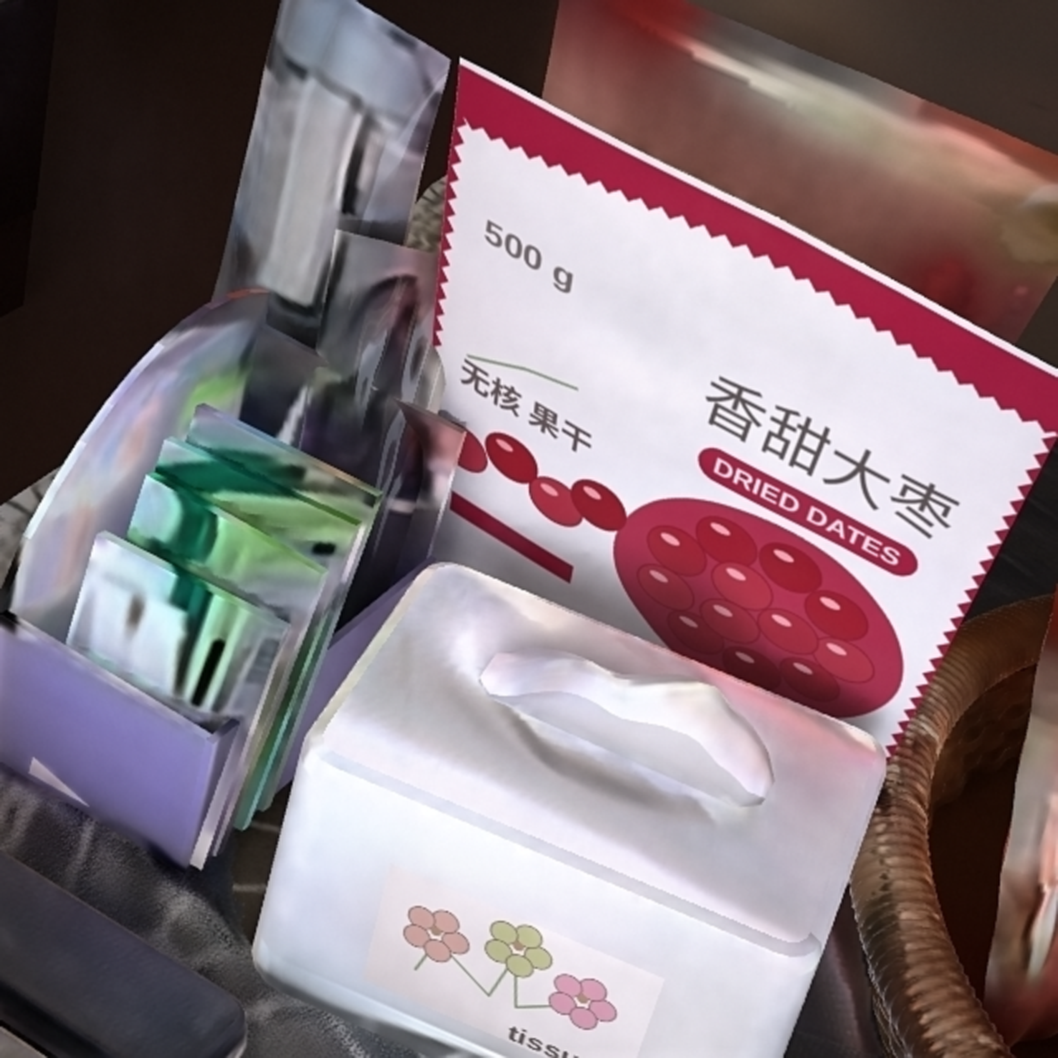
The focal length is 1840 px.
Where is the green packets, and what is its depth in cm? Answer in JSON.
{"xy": [202, 557], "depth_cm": 53.9}
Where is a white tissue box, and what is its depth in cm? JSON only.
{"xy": [529, 744], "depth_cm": 51.2}
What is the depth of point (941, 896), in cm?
63.0
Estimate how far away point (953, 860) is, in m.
0.646
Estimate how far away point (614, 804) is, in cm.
50.1
